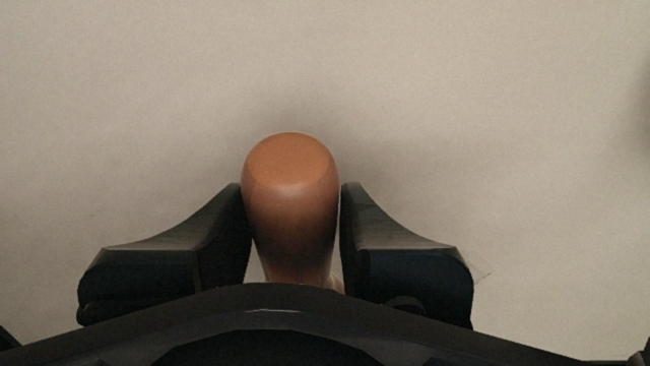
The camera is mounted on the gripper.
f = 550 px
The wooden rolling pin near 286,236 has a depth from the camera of 15 centimetres.
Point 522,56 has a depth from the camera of 25 centimetres.
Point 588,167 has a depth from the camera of 31 centimetres.
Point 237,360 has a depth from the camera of 8 centimetres.
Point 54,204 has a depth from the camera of 32 centimetres.
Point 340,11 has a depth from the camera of 23 centimetres.
